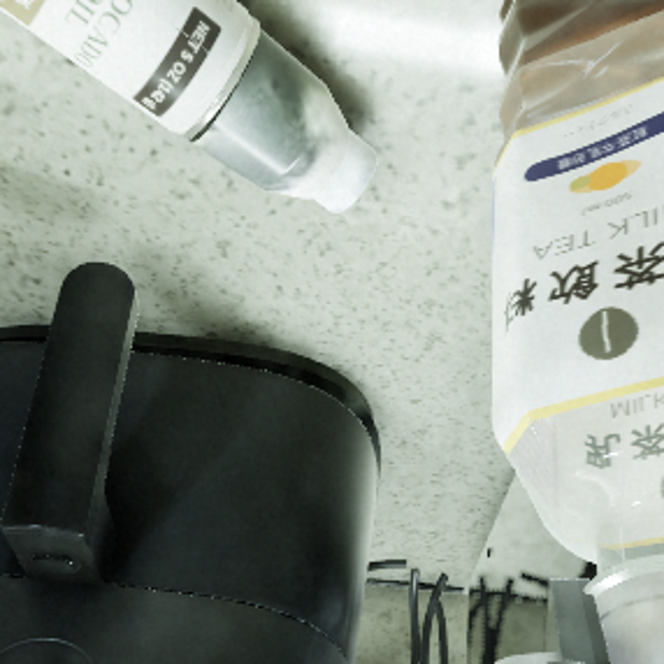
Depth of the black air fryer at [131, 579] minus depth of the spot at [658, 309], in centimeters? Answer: The black air fryer at [131, 579] is 24.9 cm farther back.
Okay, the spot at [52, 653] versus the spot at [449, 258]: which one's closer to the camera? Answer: The nearer one is the spot at [52, 653].
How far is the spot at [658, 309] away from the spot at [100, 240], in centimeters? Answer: 35.7 cm or so.
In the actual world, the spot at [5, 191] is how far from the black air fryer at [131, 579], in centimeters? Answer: About 19.0 cm, straight-line.
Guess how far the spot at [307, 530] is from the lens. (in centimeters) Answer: Estimated at 44.5 cm.
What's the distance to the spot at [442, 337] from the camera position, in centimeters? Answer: It's about 48.8 cm away.
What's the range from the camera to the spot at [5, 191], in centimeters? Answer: Around 45.4 cm.
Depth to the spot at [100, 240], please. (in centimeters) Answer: Somewhere near 46.9 cm.
